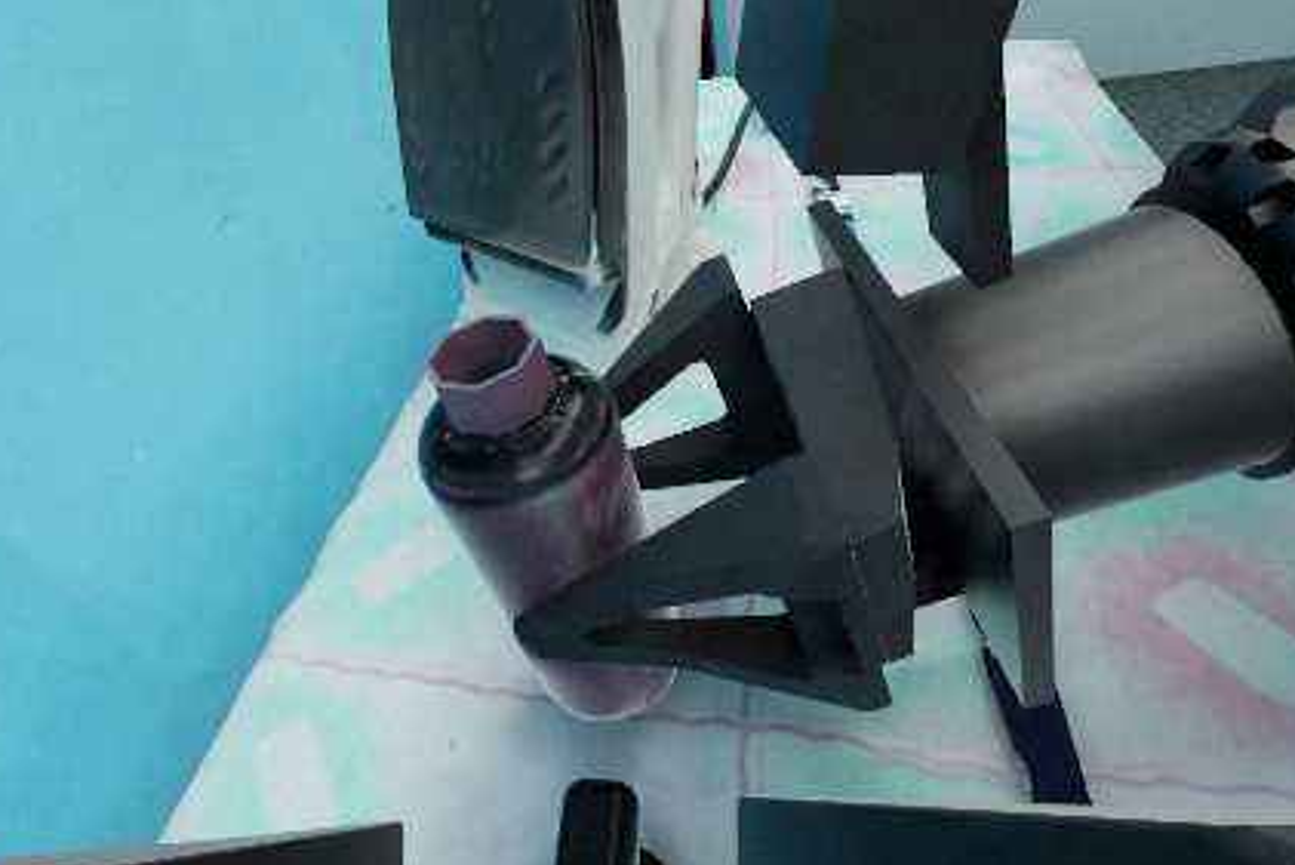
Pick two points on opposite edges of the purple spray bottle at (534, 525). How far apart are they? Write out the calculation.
Actual span ≈ 4.1 cm
Edge pixels: (467, 559), (636, 475)
Apparent span = √((636 − 467)² + (559 − 475)²) = 189 px
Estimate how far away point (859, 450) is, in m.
0.127
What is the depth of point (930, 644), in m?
0.212
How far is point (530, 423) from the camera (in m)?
0.140
